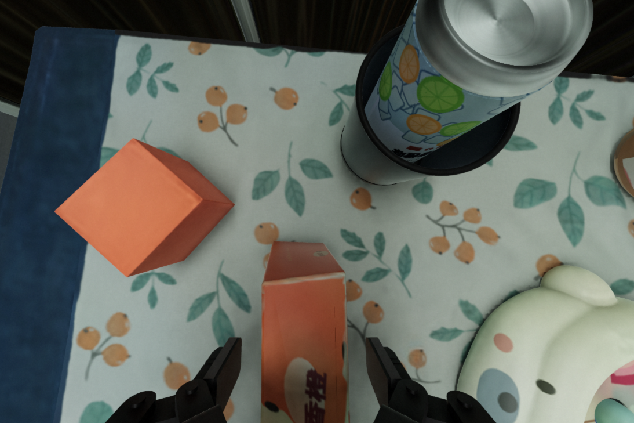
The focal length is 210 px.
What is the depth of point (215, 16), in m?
0.495
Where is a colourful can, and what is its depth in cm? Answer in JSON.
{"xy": [473, 17], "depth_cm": 7.6}
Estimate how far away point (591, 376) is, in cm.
15.0
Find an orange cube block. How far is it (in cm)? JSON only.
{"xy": [152, 202], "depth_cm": 14.3}
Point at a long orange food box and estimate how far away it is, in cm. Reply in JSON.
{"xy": [303, 300], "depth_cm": 12.0}
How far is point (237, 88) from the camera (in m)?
0.219
